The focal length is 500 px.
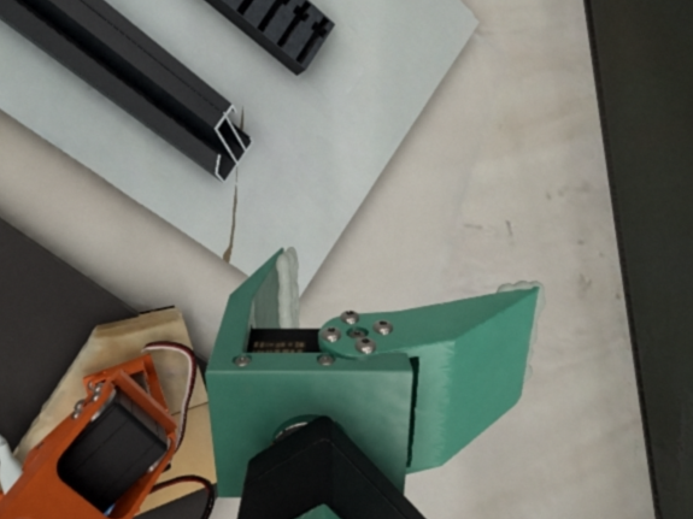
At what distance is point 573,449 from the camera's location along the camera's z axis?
500mm

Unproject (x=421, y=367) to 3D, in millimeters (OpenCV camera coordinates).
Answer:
(19, 27, 128)

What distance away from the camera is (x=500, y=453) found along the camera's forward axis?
459 millimetres

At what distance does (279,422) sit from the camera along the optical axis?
0.121m

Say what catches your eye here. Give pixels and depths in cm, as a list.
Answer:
- black metal profile rail (35,3): 24.5 cm

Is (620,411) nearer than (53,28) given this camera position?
No

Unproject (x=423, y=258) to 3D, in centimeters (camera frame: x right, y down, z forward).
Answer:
(6.2, -0.2, 40.0)

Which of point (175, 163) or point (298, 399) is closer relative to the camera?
point (298, 399)

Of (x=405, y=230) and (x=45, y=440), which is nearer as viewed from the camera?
(x=45, y=440)

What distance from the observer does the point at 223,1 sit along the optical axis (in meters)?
0.281

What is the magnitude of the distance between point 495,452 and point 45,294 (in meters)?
0.384

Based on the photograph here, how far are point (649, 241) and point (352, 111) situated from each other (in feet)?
1.036

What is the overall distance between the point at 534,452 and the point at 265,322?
404 mm

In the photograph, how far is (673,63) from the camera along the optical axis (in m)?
0.401

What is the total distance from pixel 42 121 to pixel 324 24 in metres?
0.180

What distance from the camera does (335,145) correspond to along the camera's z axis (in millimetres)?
340

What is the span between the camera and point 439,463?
0.473 ft

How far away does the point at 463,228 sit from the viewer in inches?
16.33
